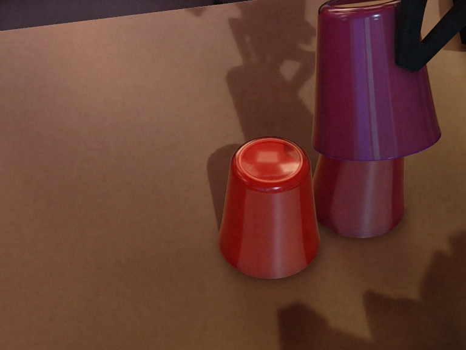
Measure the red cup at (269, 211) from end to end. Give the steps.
Actual size ≈ 10.2 cm
Edges: (269, 136), (269, 278)
Apparent size = 278 - 136 = 142 px
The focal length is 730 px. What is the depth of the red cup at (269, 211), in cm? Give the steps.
Distance = focal length · actual size / apparent size = 730 · 10.2 / 142 = 52.4 cm
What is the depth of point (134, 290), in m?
0.52
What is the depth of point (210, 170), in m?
0.61
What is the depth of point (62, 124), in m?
0.65
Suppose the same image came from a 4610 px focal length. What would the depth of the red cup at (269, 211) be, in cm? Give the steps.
Distance = focal length · actual size / apparent size = 4610 · 10.2 / 142 = 331.1 cm
